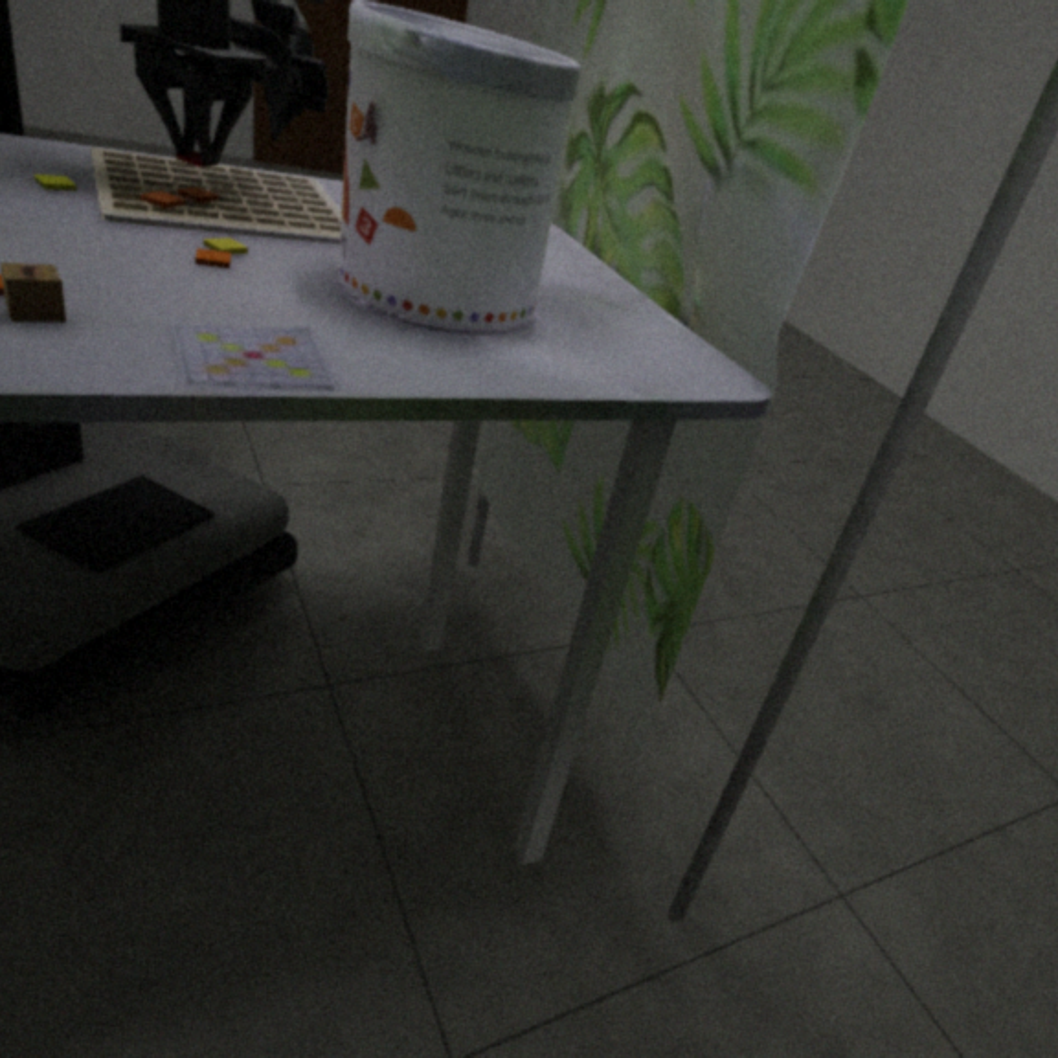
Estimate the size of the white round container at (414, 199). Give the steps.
Physical size ≈ 18.8 cm
Edge pixels: (420, 326), (460, 81)
Apparent size = √((460 - 420)² + (326 - 81)²) = 248 px
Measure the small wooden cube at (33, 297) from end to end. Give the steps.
Physical size ≈ 3.8 cm
Edge pixels: (33, 264), (33, 322)
Apparent size = 322 - 264 = 58 px
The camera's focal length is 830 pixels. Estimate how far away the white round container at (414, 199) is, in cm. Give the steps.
Depth = focal length × physical size / apparent size = 830 × 18.8 / 248 = 62.9 cm
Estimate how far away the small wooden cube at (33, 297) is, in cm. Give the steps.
Depth = focal length × physical size / apparent size = 830 × 3.8 / 58 = 54.4 cm
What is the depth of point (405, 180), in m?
0.638
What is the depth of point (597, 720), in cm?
140.8
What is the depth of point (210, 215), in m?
0.788
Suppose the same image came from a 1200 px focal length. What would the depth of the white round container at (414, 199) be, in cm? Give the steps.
Depth = focal length × physical size / apparent size = 1200 × 18.8 / 248 = 91.0 cm
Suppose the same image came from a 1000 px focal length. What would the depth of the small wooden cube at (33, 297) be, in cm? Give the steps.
Depth = focal length × physical size / apparent size = 1000 × 3.8 / 58 = 65.5 cm
